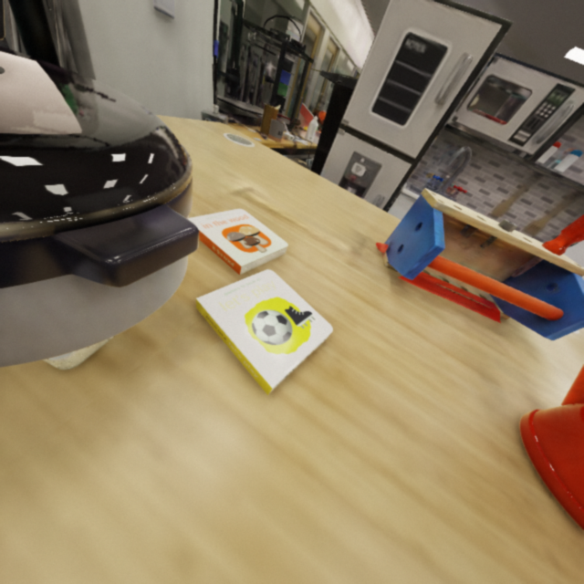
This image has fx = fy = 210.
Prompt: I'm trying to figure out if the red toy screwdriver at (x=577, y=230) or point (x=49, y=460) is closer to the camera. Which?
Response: point (x=49, y=460)

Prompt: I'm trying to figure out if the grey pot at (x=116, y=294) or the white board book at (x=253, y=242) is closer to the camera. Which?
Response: the grey pot

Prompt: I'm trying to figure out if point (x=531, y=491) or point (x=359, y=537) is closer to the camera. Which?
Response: point (x=359, y=537)

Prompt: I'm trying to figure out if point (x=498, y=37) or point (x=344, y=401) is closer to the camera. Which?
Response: point (x=344, y=401)

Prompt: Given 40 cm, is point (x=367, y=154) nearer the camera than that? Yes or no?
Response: no

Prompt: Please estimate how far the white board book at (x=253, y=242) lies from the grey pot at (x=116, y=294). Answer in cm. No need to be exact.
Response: 20 cm

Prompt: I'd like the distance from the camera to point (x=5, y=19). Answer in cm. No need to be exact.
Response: 53 cm

